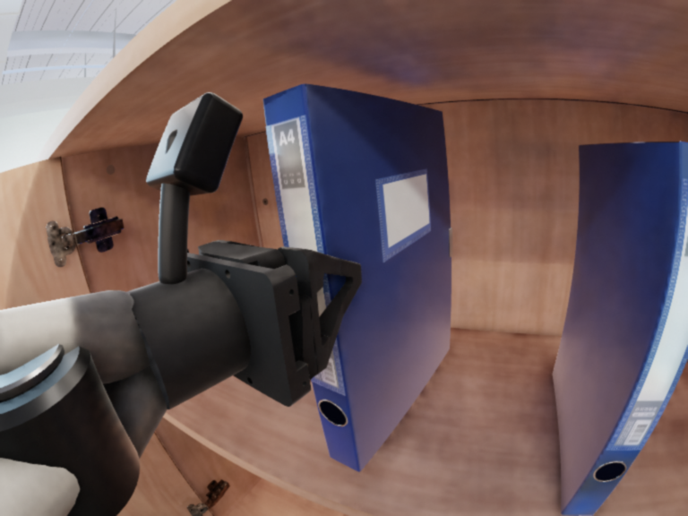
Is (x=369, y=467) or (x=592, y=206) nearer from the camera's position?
(x=592, y=206)

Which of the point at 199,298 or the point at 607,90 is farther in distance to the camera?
the point at 607,90

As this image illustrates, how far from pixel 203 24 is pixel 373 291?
0.682 feet

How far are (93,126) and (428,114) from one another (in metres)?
0.346

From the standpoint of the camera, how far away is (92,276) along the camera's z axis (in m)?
0.360

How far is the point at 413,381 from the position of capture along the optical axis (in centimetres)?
33.2

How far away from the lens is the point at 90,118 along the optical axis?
0.670 ft

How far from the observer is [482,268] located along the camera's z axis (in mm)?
497

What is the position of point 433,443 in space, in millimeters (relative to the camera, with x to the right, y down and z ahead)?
(102, 212, 313)

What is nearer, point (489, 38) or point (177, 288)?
point (177, 288)

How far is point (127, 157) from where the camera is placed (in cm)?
39.7

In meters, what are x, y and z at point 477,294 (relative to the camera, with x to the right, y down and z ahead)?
(0.230, 0.062, 0.514)

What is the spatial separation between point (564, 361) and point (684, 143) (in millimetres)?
319

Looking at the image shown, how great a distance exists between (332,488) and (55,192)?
494 mm

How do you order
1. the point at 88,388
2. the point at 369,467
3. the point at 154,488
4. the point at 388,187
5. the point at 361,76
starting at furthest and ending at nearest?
the point at 154,488 > the point at 369,467 > the point at 361,76 > the point at 388,187 > the point at 88,388

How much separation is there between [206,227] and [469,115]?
49.2 cm

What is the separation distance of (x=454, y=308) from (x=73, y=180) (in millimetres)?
644

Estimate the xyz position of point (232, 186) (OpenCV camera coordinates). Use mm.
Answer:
(-224, -143, 606)

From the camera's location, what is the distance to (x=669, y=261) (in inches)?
4.30

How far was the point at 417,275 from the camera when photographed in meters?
0.305

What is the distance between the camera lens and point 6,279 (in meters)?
0.248

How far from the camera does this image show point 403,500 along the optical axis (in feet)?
0.811

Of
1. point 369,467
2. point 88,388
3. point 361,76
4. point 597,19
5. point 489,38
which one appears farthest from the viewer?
point 369,467
